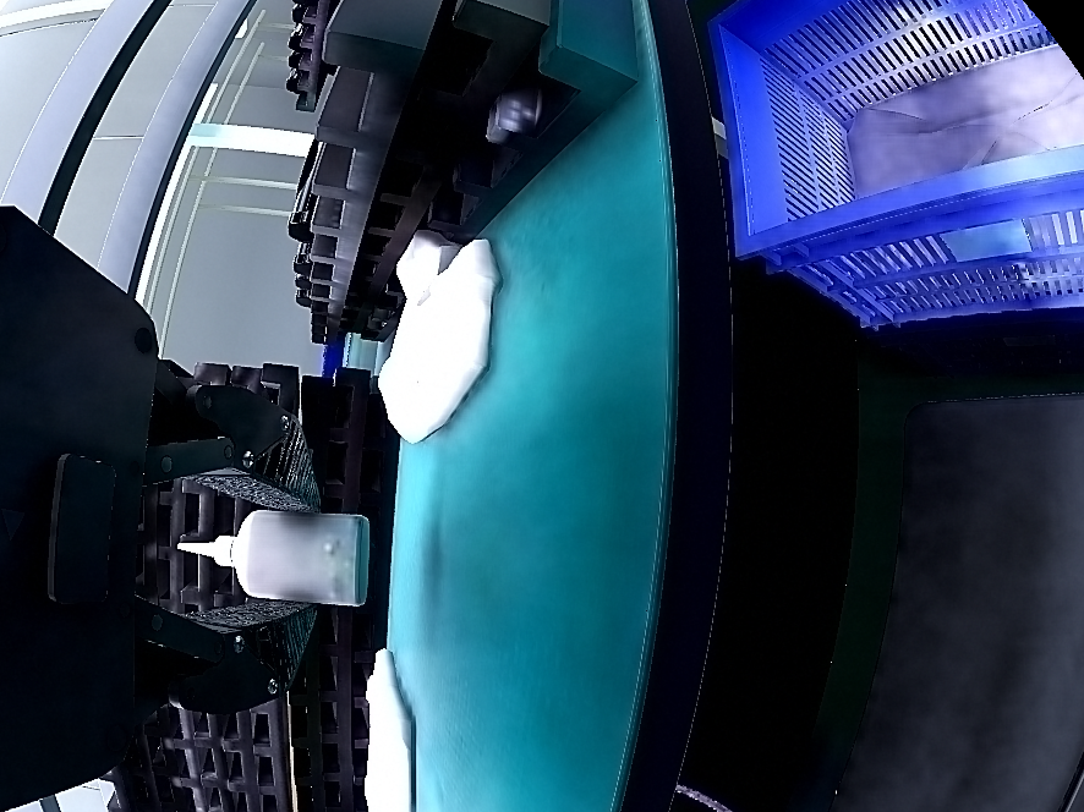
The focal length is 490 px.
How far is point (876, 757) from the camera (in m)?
0.33
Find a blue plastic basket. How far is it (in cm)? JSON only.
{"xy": [939, 180], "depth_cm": 16.6}
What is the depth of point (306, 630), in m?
0.17
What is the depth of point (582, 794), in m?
0.08
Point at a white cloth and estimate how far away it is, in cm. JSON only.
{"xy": [417, 377], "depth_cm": 18.9}
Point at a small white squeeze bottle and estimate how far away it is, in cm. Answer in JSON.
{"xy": [275, 549], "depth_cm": 17.5}
